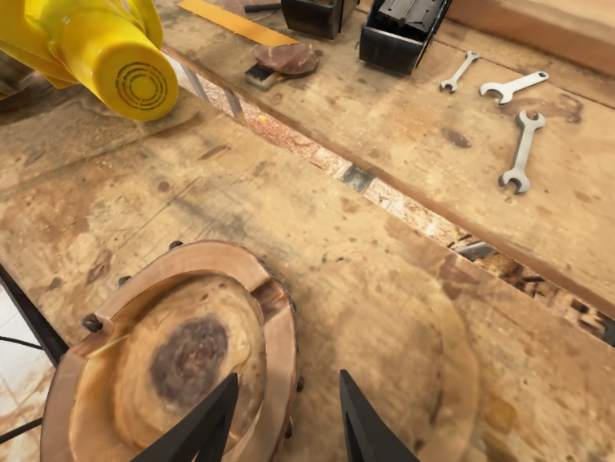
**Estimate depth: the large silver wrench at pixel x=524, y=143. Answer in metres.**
Approximately 0.218 m.

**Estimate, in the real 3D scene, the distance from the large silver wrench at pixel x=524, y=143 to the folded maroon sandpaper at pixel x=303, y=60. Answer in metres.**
I'd say 0.312 m.

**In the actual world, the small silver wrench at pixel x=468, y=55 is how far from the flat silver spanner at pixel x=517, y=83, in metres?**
approx 0.081 m

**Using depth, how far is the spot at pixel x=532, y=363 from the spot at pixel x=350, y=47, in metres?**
My estimate is 0.451 m.

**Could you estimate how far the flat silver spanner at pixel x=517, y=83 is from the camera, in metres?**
0.257 m, roughly.

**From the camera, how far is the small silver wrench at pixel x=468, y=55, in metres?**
Somewhere near 0.275 m.

